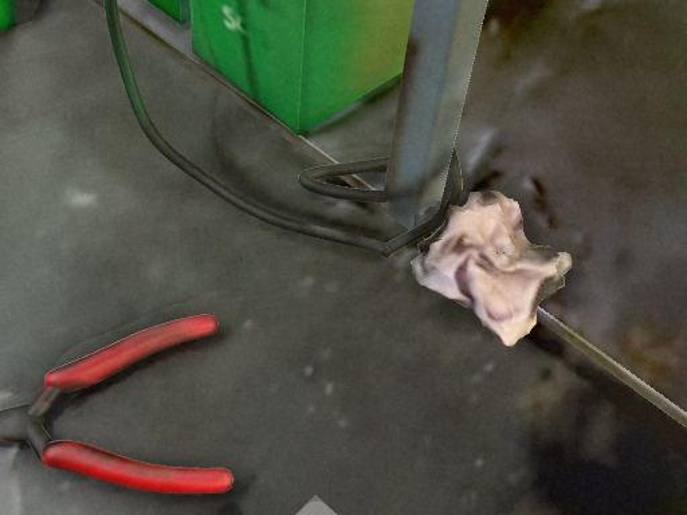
the red handled pliers seen at <31, 421> distance to camera ... 0.520 metres
depth diff pixel <86, 73> - the dark cable seen at <116, 23> ... 0.126 metres
pixel <393, 62> depth ... 0.722 metres
sensor-to-pixel <196, 467> distance ... 0.522 metres
sensor-to-pixel <585, 305> distance ... 0.613 metres
pixel <279, 258> observed depth ... 0.617 metres
measured distance the red handled pliers seen at <31, 421> to the dark cable seen at <116, 23> ... 0.242 metres
